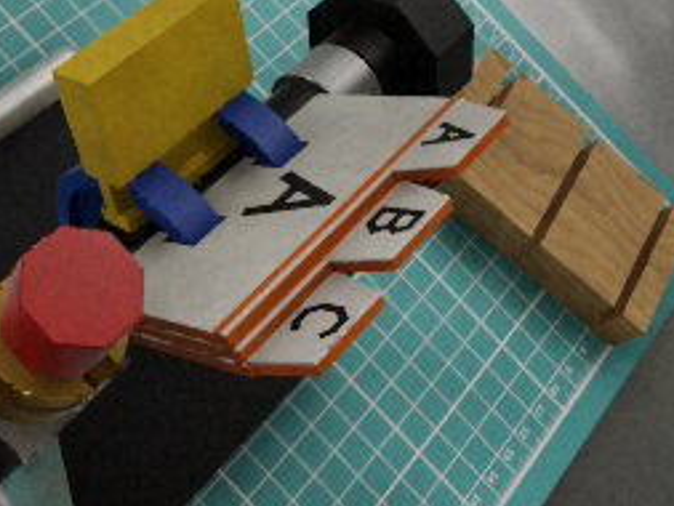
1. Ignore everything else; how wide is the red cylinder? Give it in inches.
approx. 0.9in
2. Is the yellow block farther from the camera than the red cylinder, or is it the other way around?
the yellow block
